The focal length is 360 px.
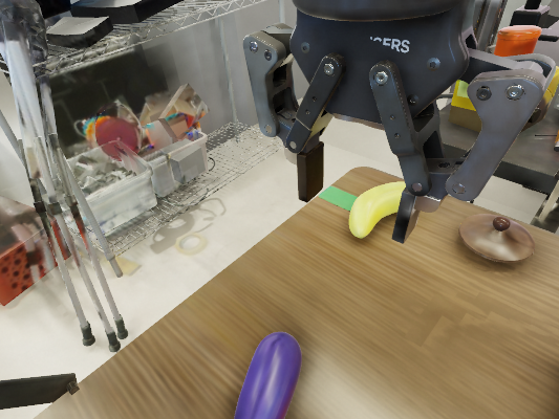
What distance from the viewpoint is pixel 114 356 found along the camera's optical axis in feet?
0.849

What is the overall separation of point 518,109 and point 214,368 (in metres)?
0.227

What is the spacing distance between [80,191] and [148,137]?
1.749 feet

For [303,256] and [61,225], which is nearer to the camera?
[303,256]

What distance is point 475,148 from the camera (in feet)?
0.499

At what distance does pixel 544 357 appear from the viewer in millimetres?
236

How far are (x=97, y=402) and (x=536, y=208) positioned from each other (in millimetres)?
1539

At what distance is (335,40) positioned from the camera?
16.5cm

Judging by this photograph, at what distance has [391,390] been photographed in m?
0.227

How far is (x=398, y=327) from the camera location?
260 millimetres

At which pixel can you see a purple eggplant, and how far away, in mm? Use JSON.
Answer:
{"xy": [271, 359], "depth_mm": 217}

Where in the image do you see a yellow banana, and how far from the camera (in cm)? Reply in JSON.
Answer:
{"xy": [389, 193], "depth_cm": 33.3}

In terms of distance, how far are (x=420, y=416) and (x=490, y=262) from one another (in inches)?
5.75

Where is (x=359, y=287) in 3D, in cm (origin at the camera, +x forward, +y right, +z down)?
(29.0, 6.4, 6.3)

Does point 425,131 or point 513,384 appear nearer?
point 425,131

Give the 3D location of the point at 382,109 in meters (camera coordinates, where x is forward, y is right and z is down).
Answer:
(0.163, 0.046, -0.045)

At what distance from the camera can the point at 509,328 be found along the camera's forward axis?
0.253 m

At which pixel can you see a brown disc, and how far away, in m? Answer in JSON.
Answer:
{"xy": [485, 243], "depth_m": 0.293}

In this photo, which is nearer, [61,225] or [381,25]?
[381,25]

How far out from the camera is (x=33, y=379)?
219mm
